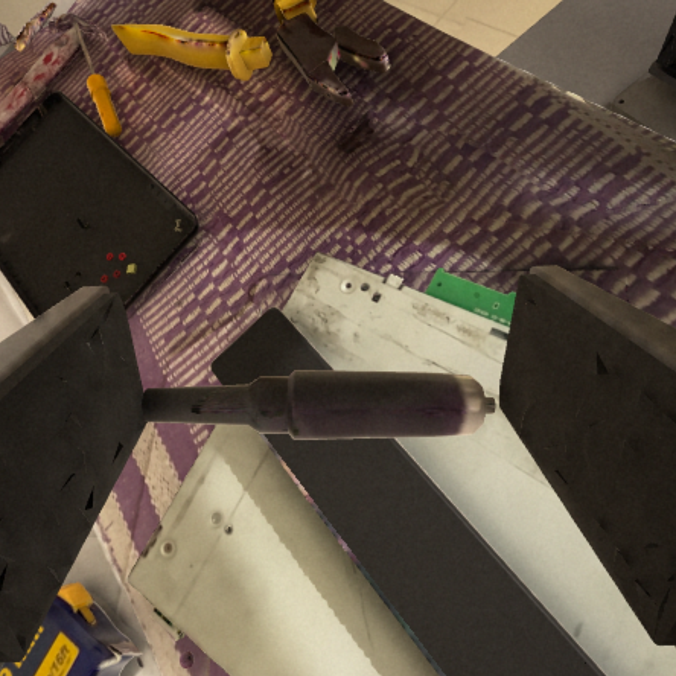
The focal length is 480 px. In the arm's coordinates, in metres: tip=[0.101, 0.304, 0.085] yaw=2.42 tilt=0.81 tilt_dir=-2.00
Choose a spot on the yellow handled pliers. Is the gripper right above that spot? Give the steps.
Yellow handled pliers: at (309, 47)
Going straight down, the gripper lands at: (405, 435)
Error right in the image ≈ -0.039 m
Error up in the image ≈ 0.236 m
Image right, in the arm's axes = (cos(yaw), sin(yaw)) = (cos(2.42), sin(2.42)) = (-0.751, 0.661)
Image up, in the arm's axes = (-sin(yaw), cos(yaw)) = (-0.661, -0.751)
Move = error right × image right + error up × image up = -0.039 × (-0.751, 0.661) + 0.236 × (-0.661, -0.751) = (-0.127, -0.203) m
Target = tip + move = (0.101, 0.304) + (-0.127, -0.203) = (-0.026, 0.101) m
Length of the move = √((-0.127)² + (-0.203)²) = 0.239 m
Lined up (within 0.02 m)? 0.239 ≥ 0.02, so no
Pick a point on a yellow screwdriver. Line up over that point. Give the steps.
Yellow screwdriver: at (93, 84)
Going straight down, the gripper lands at: (405, 435)
Error right in the image ≈ -0.206 m
Error up in the image ≈ 0.276 m
Image right, in the arm's axes = (cos(yaw), sin(yaw)) = (cos(2.42), sin(2.42)) = (-0.751, 0.661)
Image up, in the arm's axes = (-sin(yaw), cos(yaw)) = (-0.661, -0.751)
Move = error right × image right + error up × image up = -0.206 × (-0.751, 0.661) + 0.276 × (-0.661, -0.751) = (-0.028, -0.343) m
Target = tip + move = (0.101, 0.304) + (-0.028, -0.343) = (0.073, -0.039) m
Length of the move = √((-0.028)² + (-0.343)²) = 0.344 m
Lined up already (within 0.02 m)? 0.344 ≥ 0.02, so no
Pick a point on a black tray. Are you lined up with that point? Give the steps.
Black tray: at (60, 140)
Going straight down, the gripper lands at: (405, 435)
Error right in the image ≈ -0.244 m
Error up in the image ≈ 0.249 m
Image right, in the arm's axes = (cos(yaw), sin(yaw)) = (cos(2.42), sin(2.42)) = (-0.751, 0.661)
Image up, in the arm's axes = (-sin(yaw), cos(yaw)) = (-0.661, -0.751)
Move = error right × image right + error up × image up = -0.244 × (-0.751, 0.661) + 0.249 × (-0.661, -0.751) = (0.019, -0.348) m
Target = tip + move = (0.101, 0.304) + (0.019, -0.348) = (0.120, -0.044) m
Length of the move = √(0.019² + (-0.348)²) = 0.349 m
Lined up (within 0.02 m)? 0.349 ≥ 0.02, so no
